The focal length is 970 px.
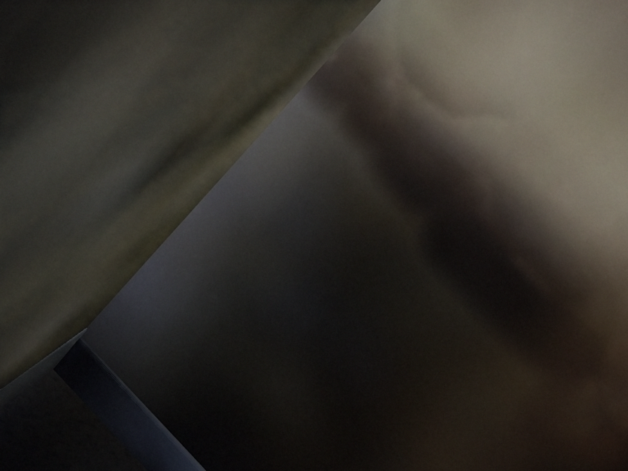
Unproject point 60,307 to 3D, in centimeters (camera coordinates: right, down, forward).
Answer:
(-27.8, 7.9, 106.0)

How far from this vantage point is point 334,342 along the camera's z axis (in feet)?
3.92

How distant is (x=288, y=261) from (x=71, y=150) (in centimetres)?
56.2

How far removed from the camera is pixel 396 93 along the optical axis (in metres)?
1.07

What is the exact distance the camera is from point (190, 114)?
32.03 inches

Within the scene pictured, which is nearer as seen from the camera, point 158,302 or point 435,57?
point 435,57

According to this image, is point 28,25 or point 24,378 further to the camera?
point 24,378

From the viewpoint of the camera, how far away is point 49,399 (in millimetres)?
1344

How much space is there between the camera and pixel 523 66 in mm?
1008

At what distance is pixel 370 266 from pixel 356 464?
271mm

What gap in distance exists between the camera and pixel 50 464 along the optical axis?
50.15 inches

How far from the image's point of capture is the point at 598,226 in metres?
1.03

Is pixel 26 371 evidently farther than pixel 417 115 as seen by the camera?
Yes

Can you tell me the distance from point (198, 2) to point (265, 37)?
19.6 cm

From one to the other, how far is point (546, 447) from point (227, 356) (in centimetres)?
41.8

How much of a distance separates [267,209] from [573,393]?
417mm

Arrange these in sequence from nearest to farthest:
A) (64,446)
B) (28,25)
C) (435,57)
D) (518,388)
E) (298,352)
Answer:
1. (28,25)
2. (435,57)
3. (518,388)
4. (298,352)
5. (64,446)

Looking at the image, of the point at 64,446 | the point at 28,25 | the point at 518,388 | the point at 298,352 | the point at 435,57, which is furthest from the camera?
the point at 64,446

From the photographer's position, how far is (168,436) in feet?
4.38

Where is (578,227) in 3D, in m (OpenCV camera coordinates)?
(0.284, -0.008, 1.035)

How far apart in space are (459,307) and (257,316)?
267mm

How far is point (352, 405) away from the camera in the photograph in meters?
1.21

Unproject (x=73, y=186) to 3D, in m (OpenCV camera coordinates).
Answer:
(-0.179, -0.037, 0.717)
